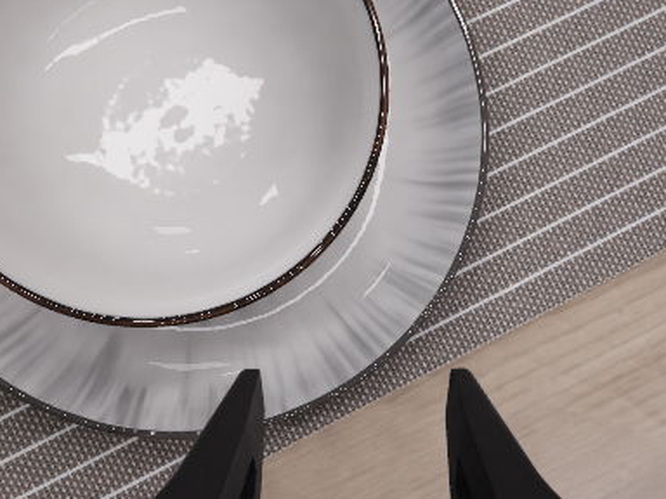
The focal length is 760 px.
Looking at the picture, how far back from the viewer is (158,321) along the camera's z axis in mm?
180

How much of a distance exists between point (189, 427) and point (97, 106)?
10.0cm

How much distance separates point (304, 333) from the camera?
0.247 metres

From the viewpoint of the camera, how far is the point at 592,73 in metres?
0.267

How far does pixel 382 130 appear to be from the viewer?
7.27 inches

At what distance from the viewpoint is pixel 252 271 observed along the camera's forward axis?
0.211m

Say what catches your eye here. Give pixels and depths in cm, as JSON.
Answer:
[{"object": "white bowl", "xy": [150, 73], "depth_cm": 23.4}]

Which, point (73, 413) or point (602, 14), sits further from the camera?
point (602, 14)

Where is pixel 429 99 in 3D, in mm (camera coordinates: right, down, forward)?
(31, -49, 248)

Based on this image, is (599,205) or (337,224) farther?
(599,205)

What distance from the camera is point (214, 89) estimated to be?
0.235 m

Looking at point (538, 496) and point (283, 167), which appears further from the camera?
point (283, 167)

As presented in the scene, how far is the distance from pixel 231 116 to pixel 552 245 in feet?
0.387

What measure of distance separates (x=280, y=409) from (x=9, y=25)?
0.133m

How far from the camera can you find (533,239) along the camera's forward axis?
0.864 ft

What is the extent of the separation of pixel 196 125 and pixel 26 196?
0.175 feet

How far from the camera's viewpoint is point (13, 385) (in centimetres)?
22.1

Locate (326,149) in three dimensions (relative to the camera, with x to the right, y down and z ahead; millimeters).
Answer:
(-2, -29, 224)
